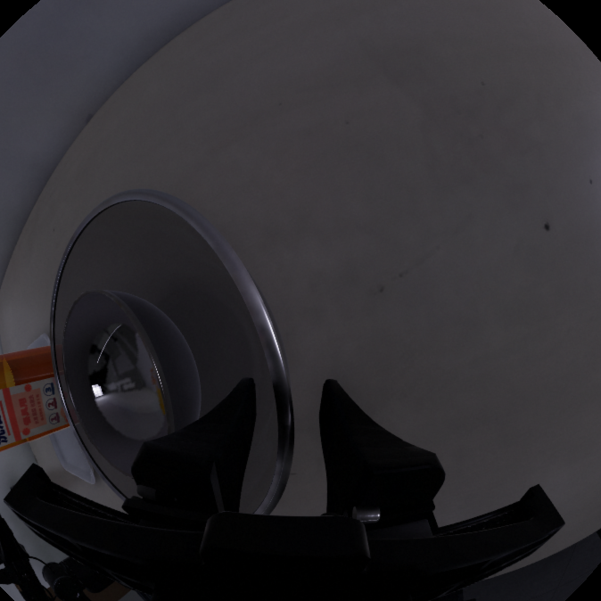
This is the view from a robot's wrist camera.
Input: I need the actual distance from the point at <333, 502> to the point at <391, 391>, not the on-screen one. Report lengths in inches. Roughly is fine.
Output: ~4 in.
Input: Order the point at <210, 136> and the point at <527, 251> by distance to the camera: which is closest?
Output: The point at <527, 251>.
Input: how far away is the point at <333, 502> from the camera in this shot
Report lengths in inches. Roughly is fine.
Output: ~3 in.
